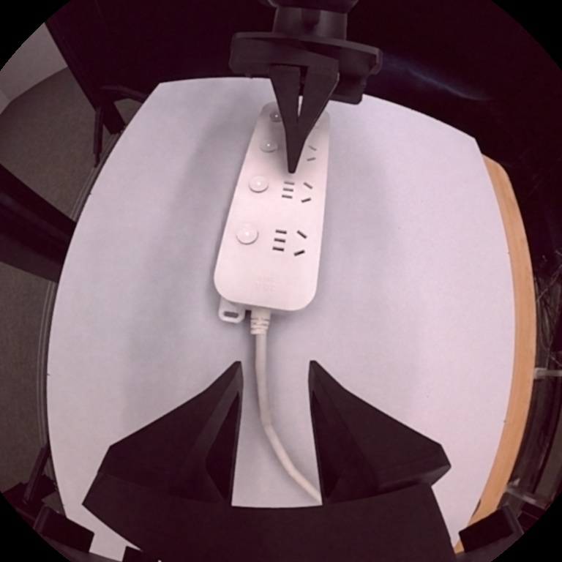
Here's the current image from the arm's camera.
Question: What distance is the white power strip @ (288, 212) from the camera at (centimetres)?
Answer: 16.6 cm.

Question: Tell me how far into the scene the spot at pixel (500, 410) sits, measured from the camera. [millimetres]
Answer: 162 mm.

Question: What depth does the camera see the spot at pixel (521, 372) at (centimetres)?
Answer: 19.0 cm.

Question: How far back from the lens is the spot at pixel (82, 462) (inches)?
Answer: 5.3 in.

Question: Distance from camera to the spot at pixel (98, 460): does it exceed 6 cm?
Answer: Yep.

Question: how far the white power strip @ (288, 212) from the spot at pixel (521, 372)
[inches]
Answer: 14.1 in.

